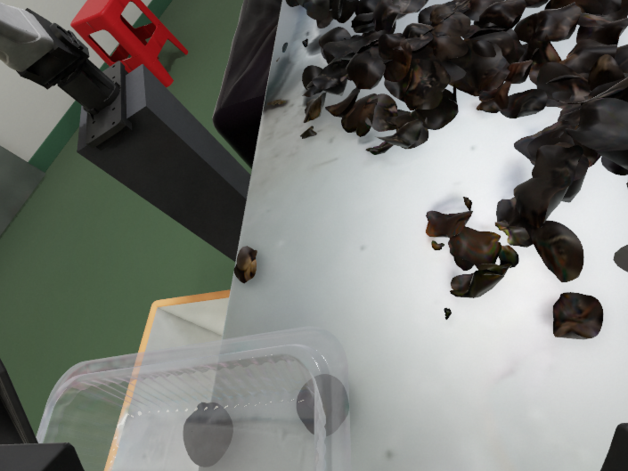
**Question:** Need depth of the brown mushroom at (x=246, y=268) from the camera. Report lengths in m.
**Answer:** 0.381 m

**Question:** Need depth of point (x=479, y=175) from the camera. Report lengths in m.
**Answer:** 0.327 m

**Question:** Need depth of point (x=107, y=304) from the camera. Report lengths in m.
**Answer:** 1.723 m

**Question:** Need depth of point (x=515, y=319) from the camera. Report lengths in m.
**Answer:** 0.262 m

